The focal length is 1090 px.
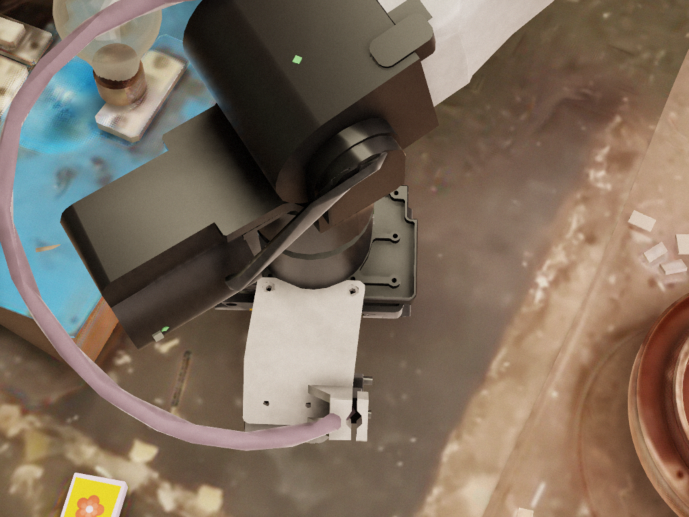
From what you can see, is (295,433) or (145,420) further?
(295,433)

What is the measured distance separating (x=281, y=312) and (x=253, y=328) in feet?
0.050

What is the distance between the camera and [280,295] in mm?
518

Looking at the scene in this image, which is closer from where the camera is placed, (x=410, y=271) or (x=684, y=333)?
(x=410, y=271)

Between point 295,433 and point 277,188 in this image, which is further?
point 295,433

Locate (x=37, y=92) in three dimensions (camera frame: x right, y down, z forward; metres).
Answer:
(-0.106, -0.057, 0.373)

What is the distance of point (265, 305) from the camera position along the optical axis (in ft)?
1.693

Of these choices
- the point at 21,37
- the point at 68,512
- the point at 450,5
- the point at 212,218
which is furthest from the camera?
the point at 21,37

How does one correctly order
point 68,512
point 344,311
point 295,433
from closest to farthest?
1. point 295,433
2. point 344,311
3. point 68,512

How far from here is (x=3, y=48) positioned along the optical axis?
0.639 meters

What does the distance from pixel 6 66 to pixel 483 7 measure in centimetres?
36.9

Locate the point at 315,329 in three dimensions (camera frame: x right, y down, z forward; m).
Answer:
(-0.014, 0.034, 0.512)

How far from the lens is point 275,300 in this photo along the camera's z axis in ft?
1.696

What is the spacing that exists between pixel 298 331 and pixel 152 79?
0.653ft

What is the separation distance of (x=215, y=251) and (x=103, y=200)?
0.047m

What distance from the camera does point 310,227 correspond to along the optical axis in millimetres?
438

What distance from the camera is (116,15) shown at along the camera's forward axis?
1.205 feet

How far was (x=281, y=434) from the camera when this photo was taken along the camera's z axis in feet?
1.503

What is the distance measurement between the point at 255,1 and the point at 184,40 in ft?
0.113

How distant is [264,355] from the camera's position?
0.511m

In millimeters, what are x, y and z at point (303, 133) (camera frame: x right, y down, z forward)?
(-13, -40, 351)

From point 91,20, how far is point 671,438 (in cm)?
41.5

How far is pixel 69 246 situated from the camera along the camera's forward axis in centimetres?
58.9
